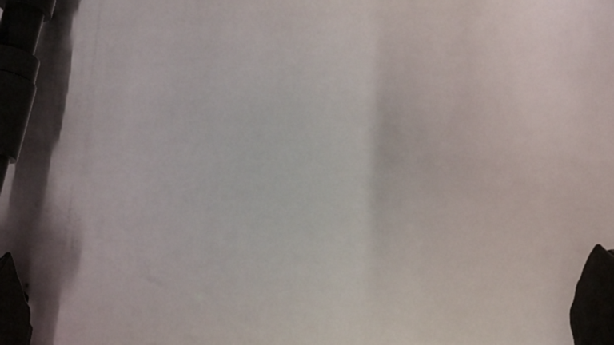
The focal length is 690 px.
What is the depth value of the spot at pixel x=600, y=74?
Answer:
approx. 22.7 centimetres
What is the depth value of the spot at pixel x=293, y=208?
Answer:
approx. 25.5 centimetres
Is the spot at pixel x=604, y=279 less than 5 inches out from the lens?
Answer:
yes
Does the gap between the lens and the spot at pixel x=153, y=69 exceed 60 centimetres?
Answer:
no
